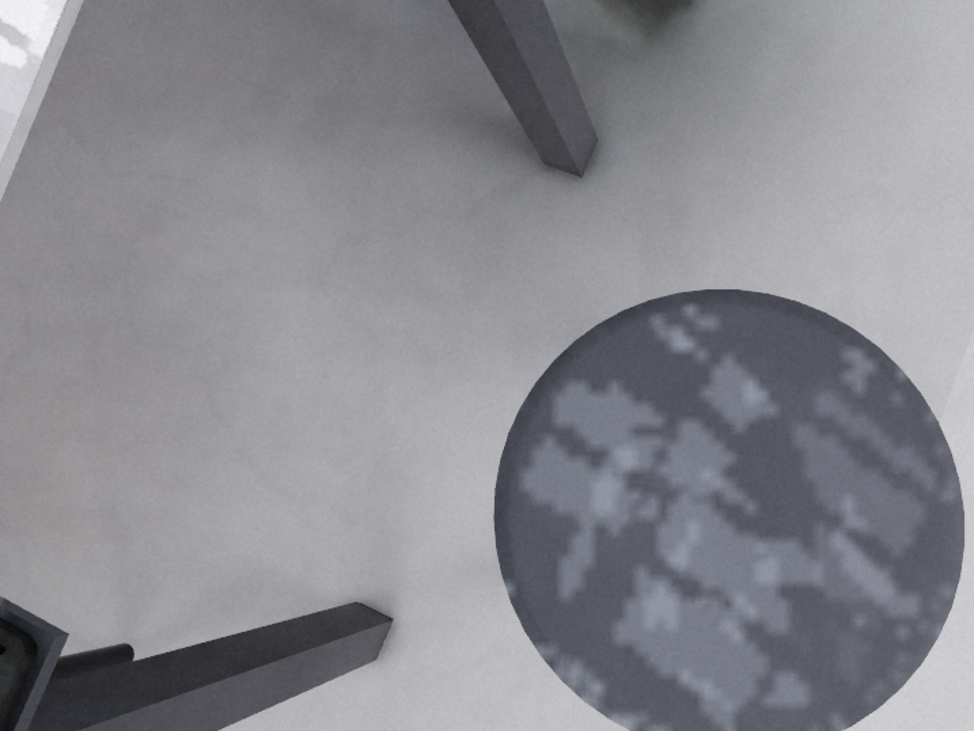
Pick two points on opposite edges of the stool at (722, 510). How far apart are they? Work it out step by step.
Actual size ≈ 32.6 cm
Edge pixels: (494, 510), (964, 510)
Size in the image = 964 - 494 = 470 px
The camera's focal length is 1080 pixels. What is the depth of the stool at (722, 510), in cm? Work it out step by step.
Depth = focal length × actual size / size in the image = 1080 × 32.6 / 470 = 74.9 cm
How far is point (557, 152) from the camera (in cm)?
122.5
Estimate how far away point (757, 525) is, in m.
0.76
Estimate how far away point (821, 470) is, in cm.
75.2
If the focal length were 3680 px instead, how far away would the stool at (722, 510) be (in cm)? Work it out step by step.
Depth = focal length × actual size / size in the image = 3680 × 32.6 / 470 = 255.3 cm
